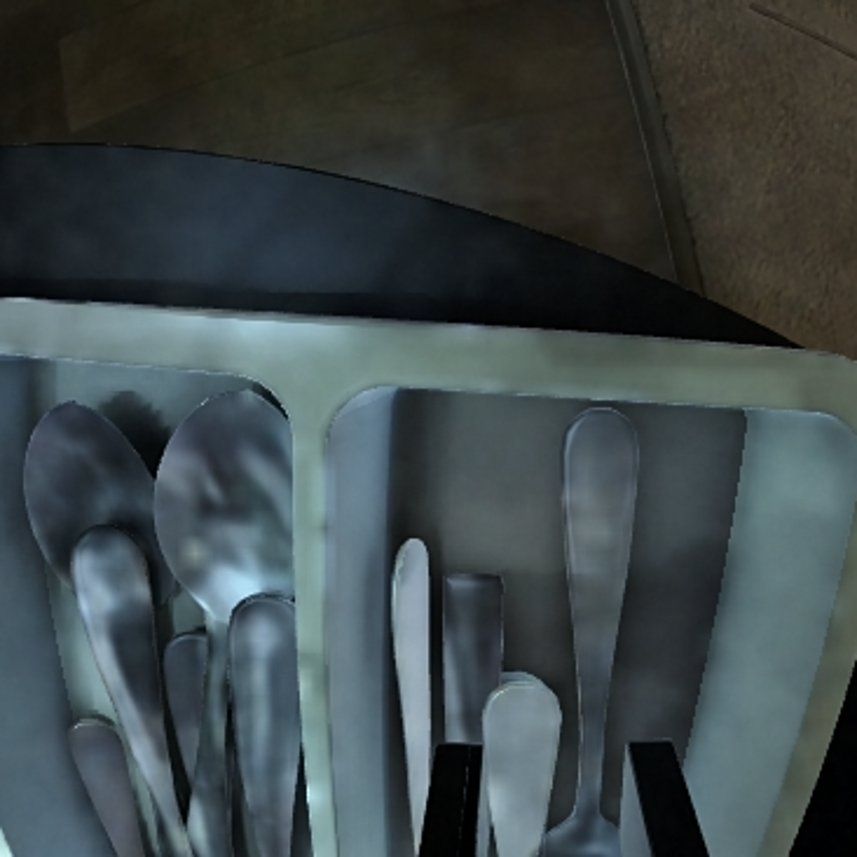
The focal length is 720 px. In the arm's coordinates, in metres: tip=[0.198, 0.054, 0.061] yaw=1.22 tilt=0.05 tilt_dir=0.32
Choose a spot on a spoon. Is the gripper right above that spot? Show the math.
Spoon: at (218, 509)
Where the gripper would land: (532, 609)
Error right in the picture ≈ -0.070 m
Error up in the picture ≈ 0.025 m
Picture right, in the arm's axes = (cos(yaw), sin(yaw)) = (cos(1.22), sin(1.22)) = (0.344, 0.939)
Picture up, in the arm's axes = (-sin(yaw), cos(yaw)) = (-0.939, 0.344)
Move = error right · picture right + error up · picture up = -0.070 · (0.344, 0.939) + 0.025 · (-0.939, 0.344) = (-0.048, -0.057) m
Goal = tip + move = (0.198, 0.054) + (-0.048, -0.057) = (0.150, -0.003) m
Length of the move = √((-0.048)² + (-0.057)²) = 0.075 m
Lined up (within 0.02 m)? 0.075 ≥ 0.02, so no
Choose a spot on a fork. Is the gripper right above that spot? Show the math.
Fork: at (598, 436)
Where the gripper would land: (532, 609)
Error right in the picture ≈ 0.013 m
Error up in the picture ≈ 0.042 m
Picture right, in the arm's axes = (cos(yaw), sin(yaw)) = (cos(1.22), sin(1.22)) = (0.344, 0.939)
Picture up, in the arm's axes = (-sin(yaw), cos(yaw)) = (-0.939, 0.344)
Move = error right · picture right + error up · picture up = 0.013 · (0.344, 0.939) + 0.042 · (-0.939, 0.344) = (-0.035, 0.027) m
Goal = tip + move = (0.198, 0.054) + (-0.035, 0.027) = (0.163, 0.081) m
Length of the move = √((-0.035)² + 0.027²) = 0.044 m
Lined up (within 0.02 m)? 0.044 ≥ 0.02, so no
